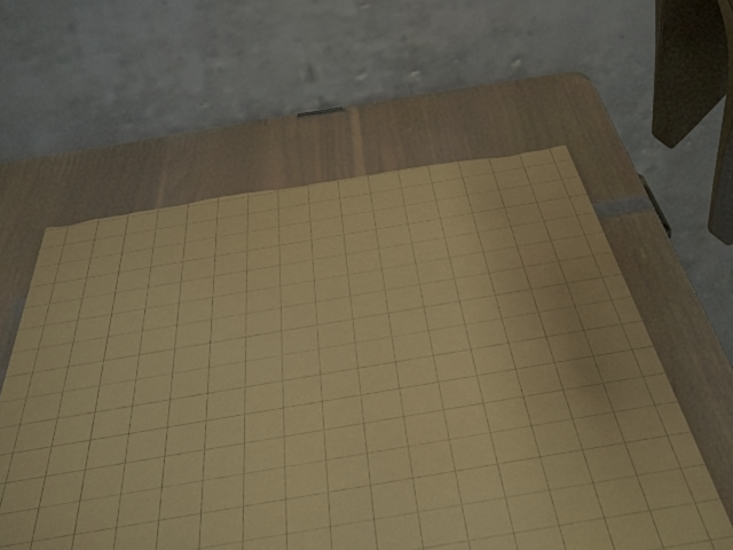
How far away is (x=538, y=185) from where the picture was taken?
841 mm

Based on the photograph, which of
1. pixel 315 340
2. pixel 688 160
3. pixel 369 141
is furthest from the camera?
pixel 688 160

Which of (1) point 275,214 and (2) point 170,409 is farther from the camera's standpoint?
(1) point 275,214

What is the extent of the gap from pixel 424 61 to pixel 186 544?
520 mm

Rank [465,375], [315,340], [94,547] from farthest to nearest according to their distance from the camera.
[315,340] → [465,375] → [94,547]

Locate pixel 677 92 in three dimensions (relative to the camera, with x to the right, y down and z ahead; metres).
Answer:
(0.130, -0.077, 0.442)

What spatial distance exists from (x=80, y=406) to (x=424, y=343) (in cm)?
23.5

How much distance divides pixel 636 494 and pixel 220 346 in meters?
0.305

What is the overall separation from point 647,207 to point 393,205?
0.648 ft

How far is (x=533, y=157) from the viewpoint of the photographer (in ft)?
2.864

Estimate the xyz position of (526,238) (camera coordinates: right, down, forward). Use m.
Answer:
(0.119, -0.027, 0.790)

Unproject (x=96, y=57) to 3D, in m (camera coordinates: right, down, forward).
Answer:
(-0.240, -0.193, 0.951)

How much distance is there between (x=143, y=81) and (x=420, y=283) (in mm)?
361

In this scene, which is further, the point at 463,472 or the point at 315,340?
the point at 315,340

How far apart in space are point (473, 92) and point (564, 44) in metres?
0.092

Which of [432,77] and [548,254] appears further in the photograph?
[432,77]

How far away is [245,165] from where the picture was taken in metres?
0.934

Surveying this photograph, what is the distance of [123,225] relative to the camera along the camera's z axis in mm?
885

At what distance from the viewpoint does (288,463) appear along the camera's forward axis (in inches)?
25.66

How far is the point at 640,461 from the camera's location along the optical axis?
0.612 metres

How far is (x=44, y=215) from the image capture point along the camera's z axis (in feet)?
3.013

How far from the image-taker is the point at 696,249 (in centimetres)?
110.7

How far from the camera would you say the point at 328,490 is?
24.81 inches
